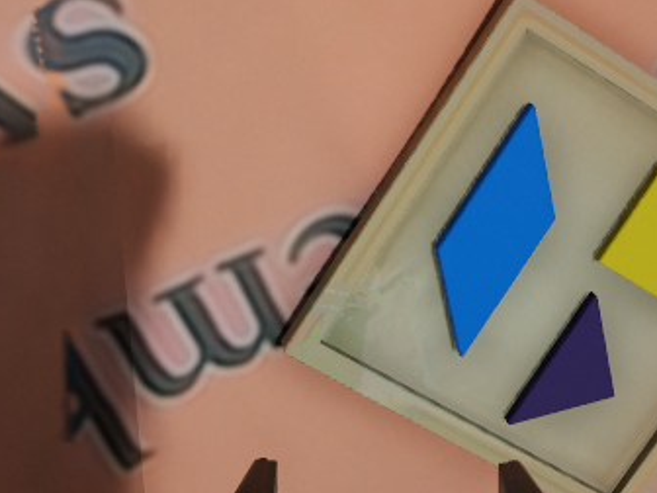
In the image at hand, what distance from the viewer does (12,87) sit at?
32.2 cm

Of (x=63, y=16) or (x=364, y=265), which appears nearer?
(x=63, y=16)

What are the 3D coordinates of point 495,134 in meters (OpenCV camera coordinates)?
(0.041, -0.028, 0.338)

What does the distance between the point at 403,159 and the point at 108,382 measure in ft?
0.304

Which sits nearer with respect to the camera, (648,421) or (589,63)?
(589,63)

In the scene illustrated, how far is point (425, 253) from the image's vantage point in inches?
13.58

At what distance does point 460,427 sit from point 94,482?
0.095 meters

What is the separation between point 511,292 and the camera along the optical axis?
1.152 feet

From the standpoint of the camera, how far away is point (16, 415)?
0.348 meters

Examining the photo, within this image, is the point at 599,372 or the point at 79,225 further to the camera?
the point at 599,372

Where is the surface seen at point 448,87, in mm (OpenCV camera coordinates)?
(29, -39, 334)

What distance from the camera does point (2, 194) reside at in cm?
33.0

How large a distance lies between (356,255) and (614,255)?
0.216 ft

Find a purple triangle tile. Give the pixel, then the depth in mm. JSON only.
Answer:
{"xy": [550, 388], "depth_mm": 356}

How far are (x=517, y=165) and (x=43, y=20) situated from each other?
0.118m

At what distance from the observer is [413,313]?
0.349 meters

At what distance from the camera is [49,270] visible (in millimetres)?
337

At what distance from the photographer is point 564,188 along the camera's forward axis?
0.344 metres

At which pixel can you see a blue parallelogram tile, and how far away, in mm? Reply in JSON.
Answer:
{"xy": [480, 224], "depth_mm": 340}
